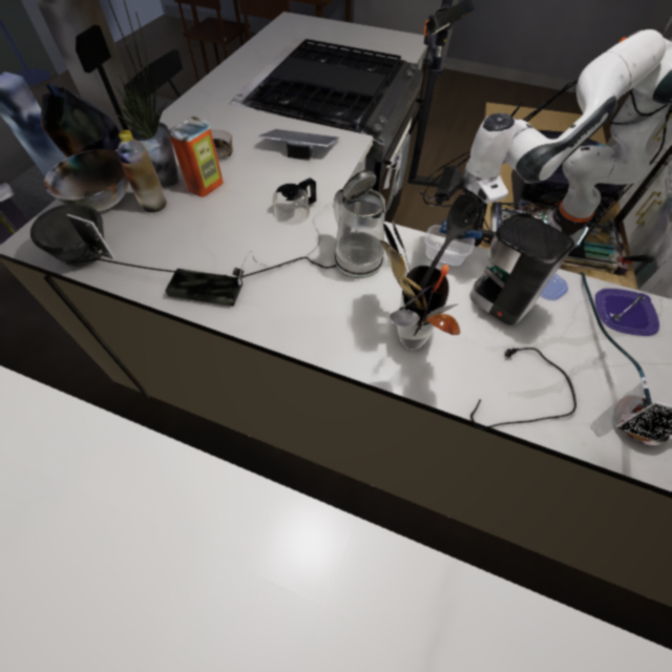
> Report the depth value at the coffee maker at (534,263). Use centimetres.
Around 98.9 centimetres.
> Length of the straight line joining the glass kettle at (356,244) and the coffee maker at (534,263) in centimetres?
Around 47.5 centimetres.
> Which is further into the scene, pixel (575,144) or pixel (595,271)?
Pixel (595,271).
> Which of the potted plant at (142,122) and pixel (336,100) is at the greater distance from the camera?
Pixel (336,100).
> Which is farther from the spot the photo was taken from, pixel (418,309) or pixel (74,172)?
Pixel (74,172).
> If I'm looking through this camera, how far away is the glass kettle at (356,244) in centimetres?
Around 116.6 centimetres.
